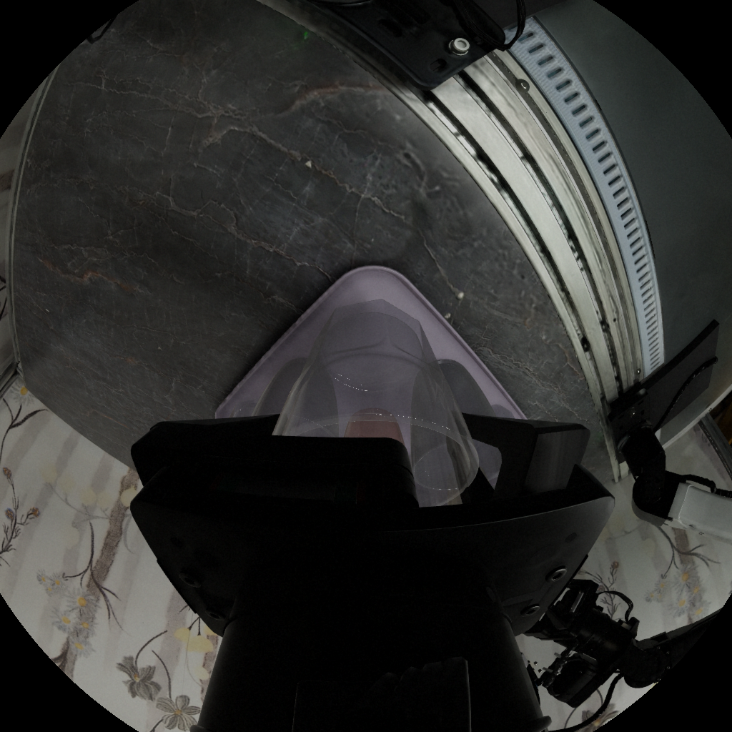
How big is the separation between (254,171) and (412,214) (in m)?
0.115

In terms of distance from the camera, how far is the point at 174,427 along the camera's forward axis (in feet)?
0.217

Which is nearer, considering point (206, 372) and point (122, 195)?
point (122, 195)

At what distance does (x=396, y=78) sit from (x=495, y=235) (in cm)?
13.4

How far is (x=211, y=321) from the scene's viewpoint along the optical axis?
242mm

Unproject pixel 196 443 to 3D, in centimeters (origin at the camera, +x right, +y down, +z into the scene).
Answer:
(-4.0, 1.8, 6.0)

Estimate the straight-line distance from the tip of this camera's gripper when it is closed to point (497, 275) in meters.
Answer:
0.161

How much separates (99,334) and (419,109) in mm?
381

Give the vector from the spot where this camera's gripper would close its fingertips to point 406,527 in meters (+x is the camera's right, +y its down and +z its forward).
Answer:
(0.004, -0.004, -0.104)

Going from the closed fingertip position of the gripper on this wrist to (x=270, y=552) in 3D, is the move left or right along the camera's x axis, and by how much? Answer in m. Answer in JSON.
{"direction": "left", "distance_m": 0.019}

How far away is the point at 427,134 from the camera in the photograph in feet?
0.493

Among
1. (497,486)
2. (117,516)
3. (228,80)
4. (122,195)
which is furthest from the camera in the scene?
(117,516)

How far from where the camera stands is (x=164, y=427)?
0.066 m

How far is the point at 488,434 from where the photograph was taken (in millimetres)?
97

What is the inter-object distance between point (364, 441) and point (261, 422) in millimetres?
58

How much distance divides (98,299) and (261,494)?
1.075 feet

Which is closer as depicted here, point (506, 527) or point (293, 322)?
point (506, 527)

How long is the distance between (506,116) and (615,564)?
2.711 ft

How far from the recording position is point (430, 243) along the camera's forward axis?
20.1 centimetres

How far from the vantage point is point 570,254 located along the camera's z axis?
0.642 feet

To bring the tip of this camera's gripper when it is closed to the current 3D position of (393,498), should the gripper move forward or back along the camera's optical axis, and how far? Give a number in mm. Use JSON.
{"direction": "back", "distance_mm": 96}

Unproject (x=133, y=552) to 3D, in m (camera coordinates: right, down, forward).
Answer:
(-0.474, 0.381, 0.386)

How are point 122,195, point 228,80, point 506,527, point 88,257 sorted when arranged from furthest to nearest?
1. point 88,257
2. point 122,195
3. point 228,80
4. point 506,527

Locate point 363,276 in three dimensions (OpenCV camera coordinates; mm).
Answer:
(-2, -67, 214)

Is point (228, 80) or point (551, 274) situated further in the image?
point (551, 274)

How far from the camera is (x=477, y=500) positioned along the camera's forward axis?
0.355ft

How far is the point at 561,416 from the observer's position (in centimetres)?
33.0
